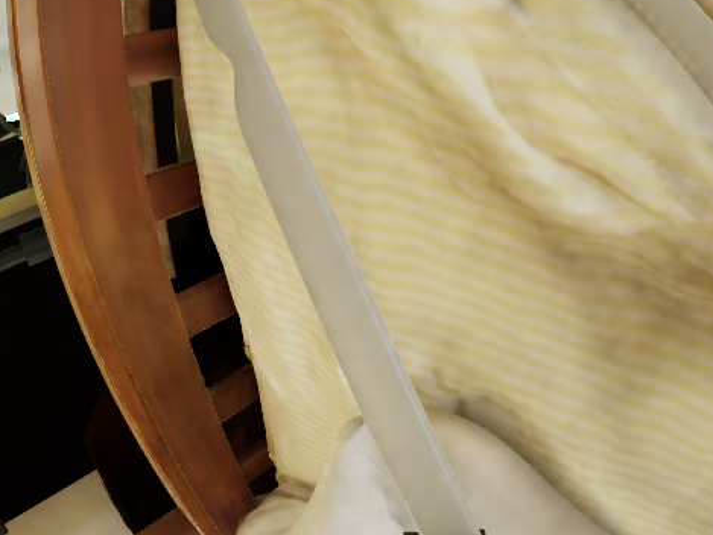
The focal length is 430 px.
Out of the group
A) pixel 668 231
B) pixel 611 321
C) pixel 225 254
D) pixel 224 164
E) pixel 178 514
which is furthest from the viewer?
pixel 178 514

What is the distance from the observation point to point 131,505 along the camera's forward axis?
4.748ft

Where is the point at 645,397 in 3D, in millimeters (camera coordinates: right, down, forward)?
(100, 46, 123)

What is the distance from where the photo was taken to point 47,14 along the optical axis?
0.571 feet

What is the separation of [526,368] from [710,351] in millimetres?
69

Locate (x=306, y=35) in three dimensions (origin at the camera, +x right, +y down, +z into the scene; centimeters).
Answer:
(-2.0, -8.6, 14.6)

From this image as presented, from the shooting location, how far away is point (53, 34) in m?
0.18

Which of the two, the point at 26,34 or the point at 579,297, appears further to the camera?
the point at 26,34

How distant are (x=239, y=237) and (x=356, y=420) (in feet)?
0.43

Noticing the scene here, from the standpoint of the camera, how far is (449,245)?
14.5 centimetres

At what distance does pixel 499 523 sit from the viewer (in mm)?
136

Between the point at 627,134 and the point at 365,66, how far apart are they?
0.259 ft

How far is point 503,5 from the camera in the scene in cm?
8.5

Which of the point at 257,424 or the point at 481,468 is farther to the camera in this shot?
the point at 257,424

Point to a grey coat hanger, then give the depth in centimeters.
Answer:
(396,424), 7.6 centimeters

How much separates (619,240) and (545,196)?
0.077 ft

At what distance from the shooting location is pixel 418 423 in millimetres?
75

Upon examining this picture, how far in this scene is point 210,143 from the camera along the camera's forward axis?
23.6 cm
